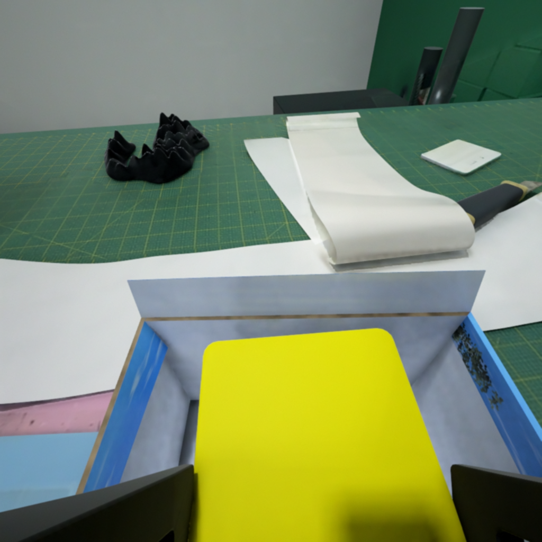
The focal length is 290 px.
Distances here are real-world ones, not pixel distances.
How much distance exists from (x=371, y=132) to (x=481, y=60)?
1315mm

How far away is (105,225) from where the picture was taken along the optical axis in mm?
330

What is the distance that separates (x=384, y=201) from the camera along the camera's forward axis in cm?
31.2

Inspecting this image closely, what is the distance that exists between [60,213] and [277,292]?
355 mm

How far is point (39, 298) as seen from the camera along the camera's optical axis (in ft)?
0.789

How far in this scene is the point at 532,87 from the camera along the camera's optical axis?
1.112 metres

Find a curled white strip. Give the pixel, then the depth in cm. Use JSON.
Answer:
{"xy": [322, 148], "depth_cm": 45.6}

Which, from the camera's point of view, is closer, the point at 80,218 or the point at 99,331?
the point at 99,331

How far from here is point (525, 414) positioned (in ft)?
0.312

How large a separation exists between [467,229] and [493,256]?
0.044 meters

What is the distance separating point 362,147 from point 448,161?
0.406ft

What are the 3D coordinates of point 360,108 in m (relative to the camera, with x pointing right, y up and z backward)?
(0.379, 0.692, -1.221)

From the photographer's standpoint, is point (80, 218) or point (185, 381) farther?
point (80, 218)

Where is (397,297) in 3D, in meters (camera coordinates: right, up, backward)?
(0.053, -0.011, -0.121)

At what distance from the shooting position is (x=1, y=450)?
0.168m

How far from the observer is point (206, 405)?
0.087 meters

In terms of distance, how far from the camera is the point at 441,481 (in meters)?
0.076

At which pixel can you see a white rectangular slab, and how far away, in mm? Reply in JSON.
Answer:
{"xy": [462, 163], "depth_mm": 409}

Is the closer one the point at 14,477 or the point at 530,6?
the point at 14,477
